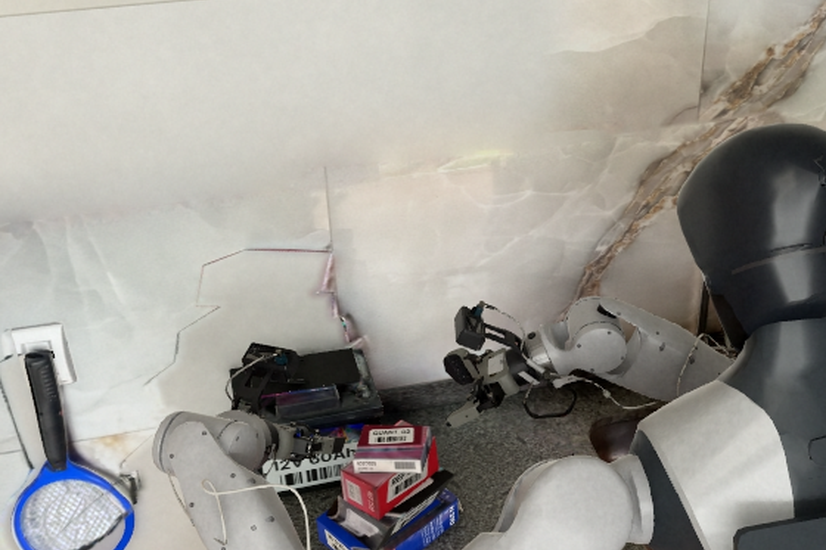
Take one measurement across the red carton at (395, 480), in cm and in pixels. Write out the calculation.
True size: about 15.6 cm
Opposite edges: (343, 496), (438, 467)
Size in the image = sqrt((438 - 343)^2 + (496 - 467)^2) = 99 px
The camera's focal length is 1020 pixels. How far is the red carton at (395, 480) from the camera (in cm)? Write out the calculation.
Distance = focal length * true size / size in the image = 1020 * 15.6 / 99 = 160.7 cm
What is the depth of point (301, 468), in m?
1.68
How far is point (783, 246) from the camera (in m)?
1.00
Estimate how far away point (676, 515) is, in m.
1.05
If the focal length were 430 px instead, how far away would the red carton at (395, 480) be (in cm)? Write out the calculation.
Distance = focal length * true size / size in the image = 430 * 15.6 / 99 = 67.8 cm
